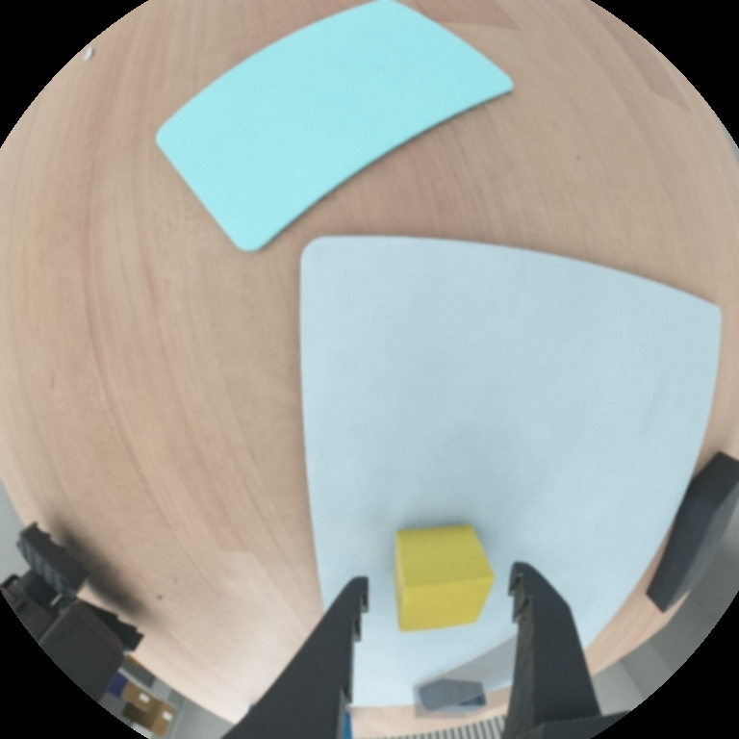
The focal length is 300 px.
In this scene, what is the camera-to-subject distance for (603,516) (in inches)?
3.36

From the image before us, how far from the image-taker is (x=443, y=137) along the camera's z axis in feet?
0.22

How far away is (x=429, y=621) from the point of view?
6.1cm

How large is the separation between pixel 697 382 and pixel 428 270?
14.0cm

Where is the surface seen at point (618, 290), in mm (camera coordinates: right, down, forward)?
(80, -26, 70)

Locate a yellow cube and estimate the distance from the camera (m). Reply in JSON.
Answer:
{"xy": [427, 575], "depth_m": 0.062}

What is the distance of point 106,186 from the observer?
6.6 centimetres

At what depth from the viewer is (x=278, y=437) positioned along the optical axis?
0.271 feet

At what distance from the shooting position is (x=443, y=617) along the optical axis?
6.1 cm

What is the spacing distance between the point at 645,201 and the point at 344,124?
0.388ft

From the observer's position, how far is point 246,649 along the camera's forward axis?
10.8cm

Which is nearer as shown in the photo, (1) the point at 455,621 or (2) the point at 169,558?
(1) the point at 455,621

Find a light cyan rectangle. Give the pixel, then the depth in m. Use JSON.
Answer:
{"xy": [272, 169], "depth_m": 0.066}

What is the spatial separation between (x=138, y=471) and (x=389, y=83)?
161mm

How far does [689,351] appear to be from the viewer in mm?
74

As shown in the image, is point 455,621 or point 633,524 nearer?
point 455,621

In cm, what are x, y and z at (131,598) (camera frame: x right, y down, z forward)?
(-15.3, 14.7, 10.4)

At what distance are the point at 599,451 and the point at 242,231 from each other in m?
0.13
